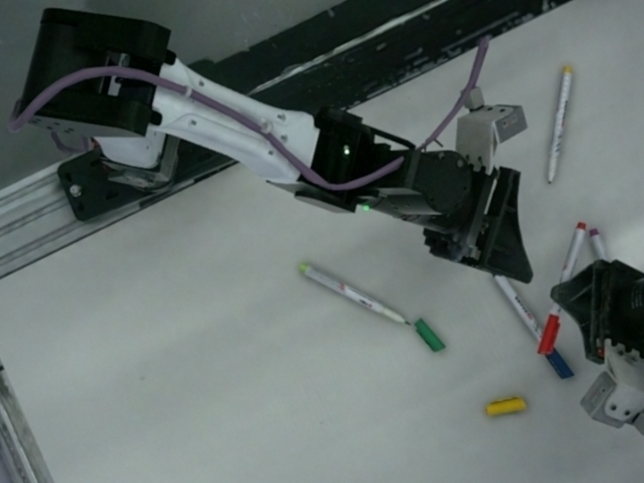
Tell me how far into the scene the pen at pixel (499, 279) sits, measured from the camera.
~4.7 feet.
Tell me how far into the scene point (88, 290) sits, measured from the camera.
~4.8 feet.
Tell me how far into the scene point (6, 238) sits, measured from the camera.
~4.8 feet.
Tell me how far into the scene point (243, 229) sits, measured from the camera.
~4.8 feet.
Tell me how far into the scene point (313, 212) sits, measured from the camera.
~4.8 feet.
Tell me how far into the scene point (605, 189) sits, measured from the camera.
~4.7 feet.
